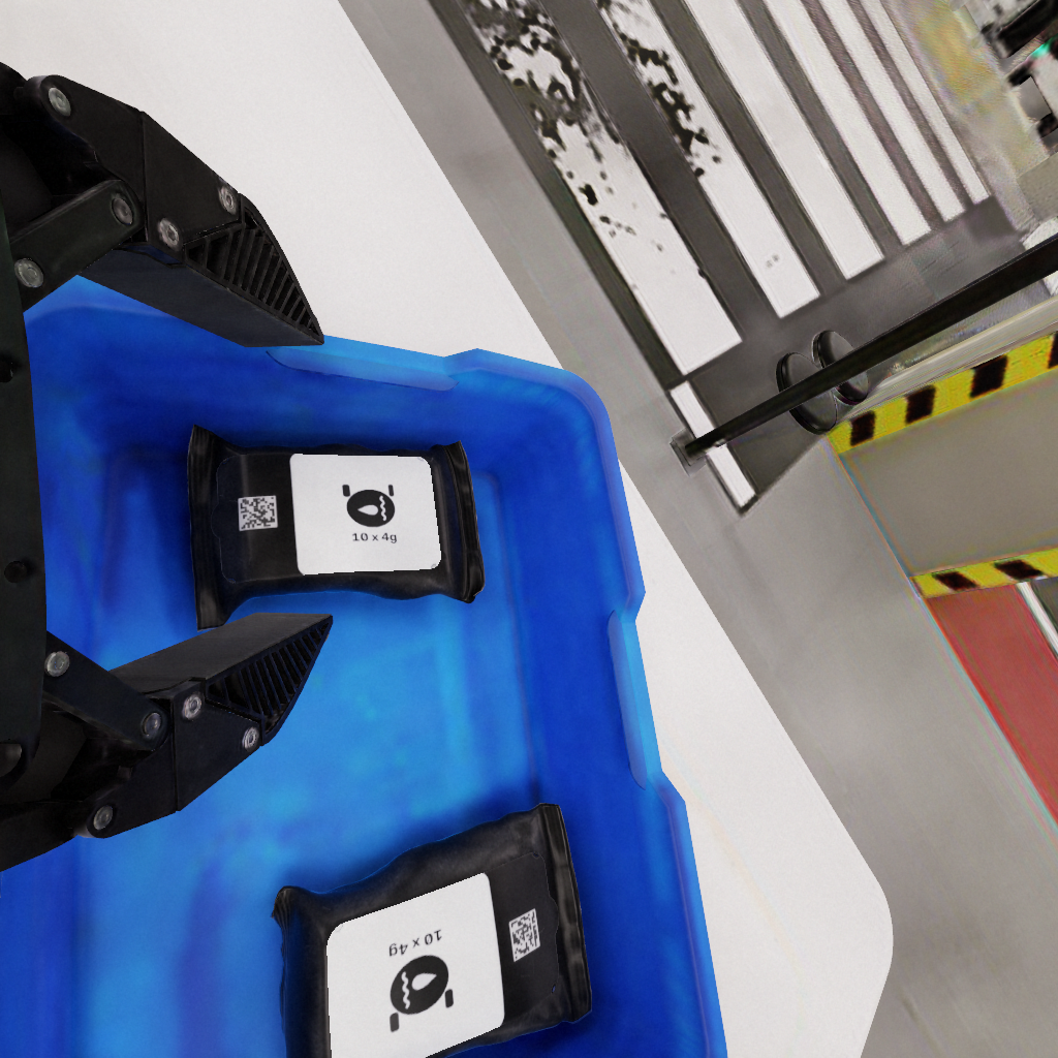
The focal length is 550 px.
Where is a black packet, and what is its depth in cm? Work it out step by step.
Location: (329, 533)
Opposite edges: (190, 528), (475, 505)
Span in the image = sqrt((475 - 190)**2 + (528 - 505)**2) = 286 px
Real span ~ 12.8 cm
Distance from the camera = focal length * real span / span in the image = 550 * 12.8 / 286 = 24.6 cm
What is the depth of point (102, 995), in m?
0.187
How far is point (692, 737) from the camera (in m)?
0.354
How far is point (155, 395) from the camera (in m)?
0.212
